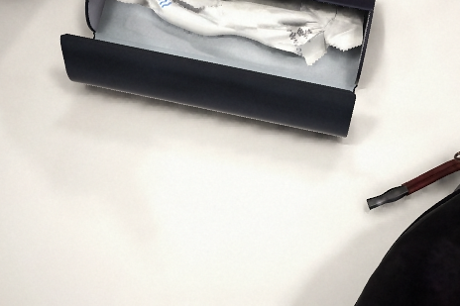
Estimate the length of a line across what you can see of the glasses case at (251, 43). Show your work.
Physical span ~ 17.0 cm
Endpoints: (85, 9), (362, 66)
Span in pixels = sqrt((362 - 85)**2 + (66 - 9)**2) = 283 px
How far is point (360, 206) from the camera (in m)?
0.49
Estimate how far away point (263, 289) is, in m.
0.48
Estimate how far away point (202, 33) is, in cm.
51.2
